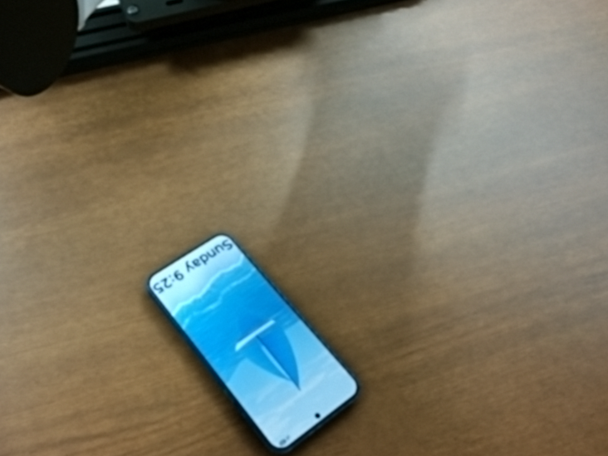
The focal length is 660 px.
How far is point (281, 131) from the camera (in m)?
0.571
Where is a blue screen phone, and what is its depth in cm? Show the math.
Location: (209, 301)
Edges: (187, 252), (321, 426)
Size in the image = sqrt((321 - 187)**2 + (426 - 252)**2) = 220 px
True size ~ 15.8 cm
Depth = focal length * true size / size in the image = 660 * 15.8 / 220 = 47.4 cm
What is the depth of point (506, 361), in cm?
46.4
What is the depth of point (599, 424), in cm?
44.1
